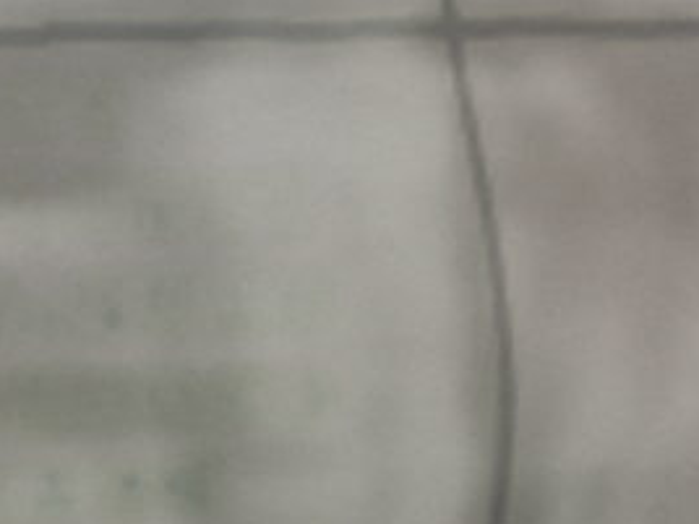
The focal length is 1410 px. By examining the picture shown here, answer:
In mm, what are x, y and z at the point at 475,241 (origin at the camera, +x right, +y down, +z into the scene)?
(6, -1, 69)

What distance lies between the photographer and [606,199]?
7.0cm

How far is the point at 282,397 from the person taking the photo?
0.07 meters

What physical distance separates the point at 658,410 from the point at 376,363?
1.4cm

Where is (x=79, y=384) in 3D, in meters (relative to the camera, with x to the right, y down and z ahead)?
(-0.013, 0.006, 0.065)

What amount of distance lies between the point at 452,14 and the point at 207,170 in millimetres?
15

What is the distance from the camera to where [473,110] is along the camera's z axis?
7.1cm

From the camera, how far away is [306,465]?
67mm

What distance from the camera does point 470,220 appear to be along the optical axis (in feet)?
0.23

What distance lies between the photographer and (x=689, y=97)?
0.07 metres

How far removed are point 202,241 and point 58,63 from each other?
1.1 cm

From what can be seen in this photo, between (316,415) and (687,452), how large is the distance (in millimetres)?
19

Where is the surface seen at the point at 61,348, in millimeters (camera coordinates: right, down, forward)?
(-13, 4, 65)

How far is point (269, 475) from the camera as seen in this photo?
67 mm

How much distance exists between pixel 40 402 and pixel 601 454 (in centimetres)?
2.7

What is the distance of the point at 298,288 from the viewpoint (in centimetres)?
6.7

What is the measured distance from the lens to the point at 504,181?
70 mm
